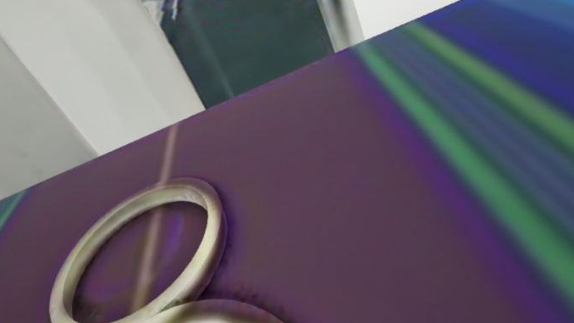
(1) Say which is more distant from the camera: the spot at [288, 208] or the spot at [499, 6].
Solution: spot at [499, 6]
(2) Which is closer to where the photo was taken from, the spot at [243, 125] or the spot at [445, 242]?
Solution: spot at [445, 242]
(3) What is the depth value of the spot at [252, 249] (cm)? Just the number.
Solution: 6.1
